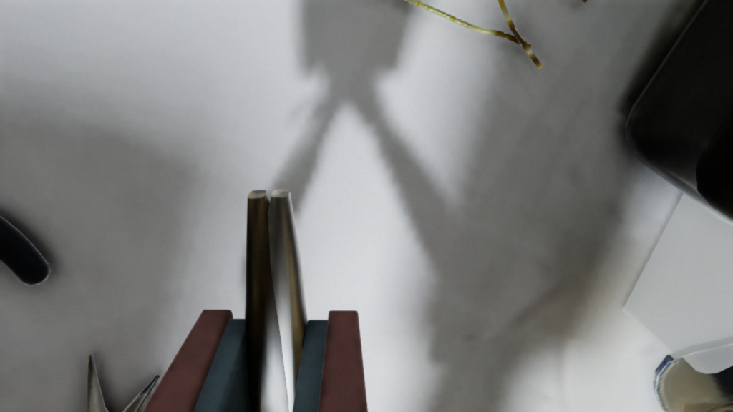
whats closer to the camera the black handled pliers at [31, 261] or the thin gold strand at [454, 19]
The thin gold strand
whats closer to the camera the point at [519, 190] or the point at [719, 390]
The point at [519, 190]
Let me know the depth of the point at [256, 144]. (Unit: centimeters)
13.3 cm
For this image, determine the depth of the point at [358, 113]. (Unit: centimeters)
12.9 cm
What distance separates the point at [301, 189] from the camera (centimeters)?
13.8 cm
I want to know how far the point at [139, 239] is from the camera. (Unit: centimeters)
14.4 cm
